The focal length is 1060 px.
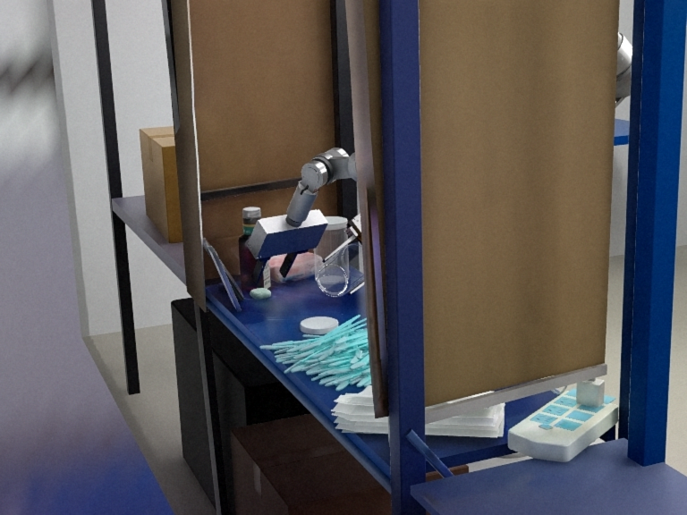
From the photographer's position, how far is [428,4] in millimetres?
1453

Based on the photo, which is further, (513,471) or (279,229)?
(279,229)

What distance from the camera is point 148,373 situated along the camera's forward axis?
409.4 cm

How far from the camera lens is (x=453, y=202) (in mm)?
1537

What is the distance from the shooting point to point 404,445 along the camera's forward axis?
1556 mm

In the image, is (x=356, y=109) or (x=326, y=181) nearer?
(x=356, y=109)

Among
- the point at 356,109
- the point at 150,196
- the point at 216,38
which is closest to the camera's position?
the point at 356,109

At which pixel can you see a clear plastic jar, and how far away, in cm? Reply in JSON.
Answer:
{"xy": [331, 279], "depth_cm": 230.6}

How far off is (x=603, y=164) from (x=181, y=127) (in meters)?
1.162

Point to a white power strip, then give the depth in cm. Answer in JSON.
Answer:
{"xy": [546, 432], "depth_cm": 164.1}

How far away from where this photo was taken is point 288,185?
2619mm

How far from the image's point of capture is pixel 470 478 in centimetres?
156.2

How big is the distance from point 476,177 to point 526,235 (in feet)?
0.422

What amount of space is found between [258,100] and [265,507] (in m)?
0.976

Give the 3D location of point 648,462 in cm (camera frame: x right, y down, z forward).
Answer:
(45.5, 30.7, 158.2)

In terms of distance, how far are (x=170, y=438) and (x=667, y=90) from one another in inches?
96.18

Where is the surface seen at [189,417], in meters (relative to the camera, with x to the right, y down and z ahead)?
(-0.464, 0.483, 3.187)

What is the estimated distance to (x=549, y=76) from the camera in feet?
5.068

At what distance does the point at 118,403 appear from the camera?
3809 mm
